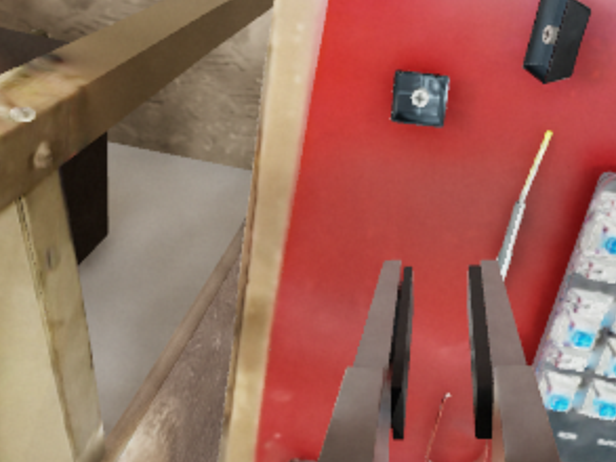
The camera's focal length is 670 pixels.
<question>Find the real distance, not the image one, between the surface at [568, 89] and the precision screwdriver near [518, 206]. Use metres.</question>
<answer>0.046 m</answer>
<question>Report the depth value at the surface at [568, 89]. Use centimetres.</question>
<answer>21.2 cm</answer>
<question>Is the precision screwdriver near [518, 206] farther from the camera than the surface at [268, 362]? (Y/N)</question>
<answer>N</answer>
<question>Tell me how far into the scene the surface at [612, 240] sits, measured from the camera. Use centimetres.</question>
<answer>20.9 cm</answer>
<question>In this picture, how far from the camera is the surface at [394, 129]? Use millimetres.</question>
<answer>232 mm</answer>
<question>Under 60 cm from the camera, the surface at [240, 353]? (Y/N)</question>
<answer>Y</answer>
